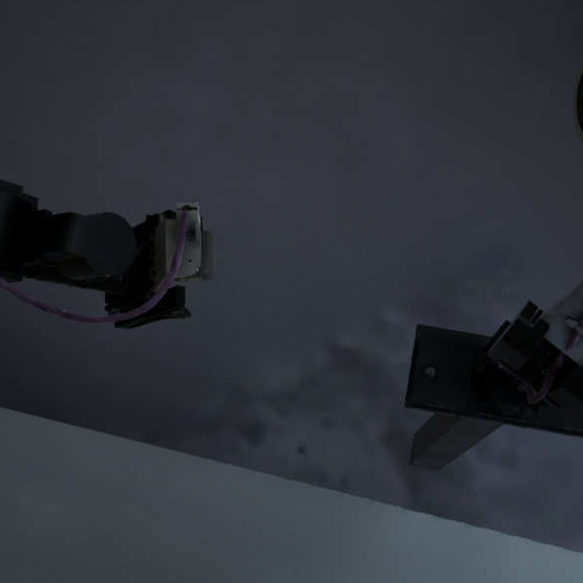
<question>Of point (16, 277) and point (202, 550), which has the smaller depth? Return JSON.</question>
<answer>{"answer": "point (202, 550)"}</answer>
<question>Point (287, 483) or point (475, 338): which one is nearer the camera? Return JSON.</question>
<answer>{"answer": "point (287, 483)"}</answer>
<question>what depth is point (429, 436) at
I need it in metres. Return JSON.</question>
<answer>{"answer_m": 2.29}</answer>
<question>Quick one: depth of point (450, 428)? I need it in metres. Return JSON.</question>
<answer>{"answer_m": 2.02}</answer>
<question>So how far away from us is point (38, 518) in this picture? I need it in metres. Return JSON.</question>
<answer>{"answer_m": 0.90}</answer>
